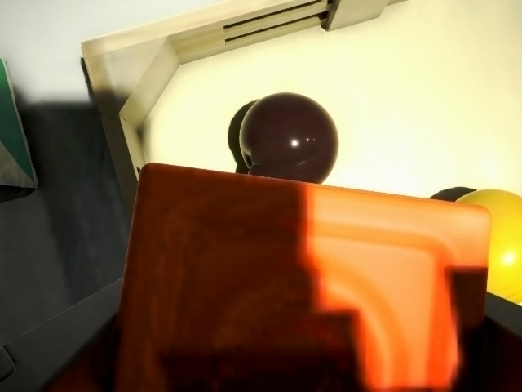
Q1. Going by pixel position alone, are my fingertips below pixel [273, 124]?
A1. Yes.

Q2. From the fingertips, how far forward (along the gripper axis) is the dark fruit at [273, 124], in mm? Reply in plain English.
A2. The forward offset of the dark fruit at [273, 124] from the gripper's fingertips along the approach axis is 169 millimeters.

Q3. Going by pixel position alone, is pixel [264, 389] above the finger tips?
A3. No.

